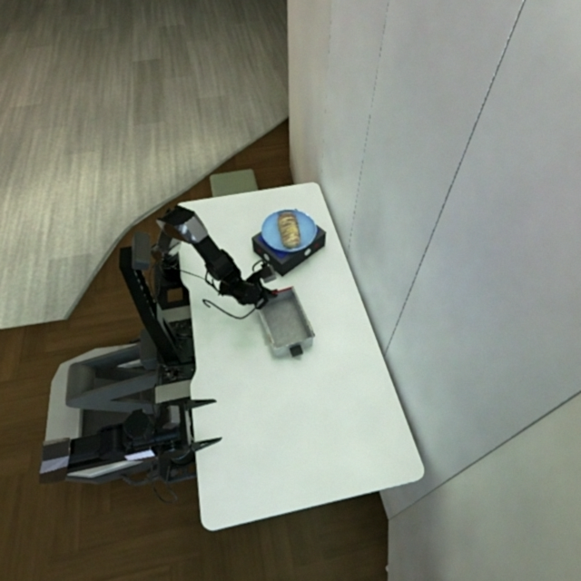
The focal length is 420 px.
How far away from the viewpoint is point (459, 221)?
752mm

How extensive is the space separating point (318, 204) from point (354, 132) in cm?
49.6

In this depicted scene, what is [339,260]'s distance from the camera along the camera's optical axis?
5.037 feet

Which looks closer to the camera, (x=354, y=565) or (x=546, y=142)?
(x=546, y=142)

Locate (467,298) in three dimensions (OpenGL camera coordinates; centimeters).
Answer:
(32.7, -1.4, -77.9)

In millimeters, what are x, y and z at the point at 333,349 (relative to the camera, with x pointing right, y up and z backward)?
(136, -188, -1329)

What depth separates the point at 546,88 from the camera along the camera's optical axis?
50.9 cm

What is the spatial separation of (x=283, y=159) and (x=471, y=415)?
2.52 meters

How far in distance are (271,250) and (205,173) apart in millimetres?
1705

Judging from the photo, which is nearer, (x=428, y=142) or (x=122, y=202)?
(x=428, y=142)

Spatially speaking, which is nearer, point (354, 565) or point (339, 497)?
point (339, 497)

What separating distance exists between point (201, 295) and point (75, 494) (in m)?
1.10

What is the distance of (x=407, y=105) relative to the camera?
0.87 m

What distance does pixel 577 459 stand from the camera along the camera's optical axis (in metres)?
0.54

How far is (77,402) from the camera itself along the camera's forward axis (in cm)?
152.9

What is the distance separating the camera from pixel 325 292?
1454 mm

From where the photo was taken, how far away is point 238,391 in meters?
1.25
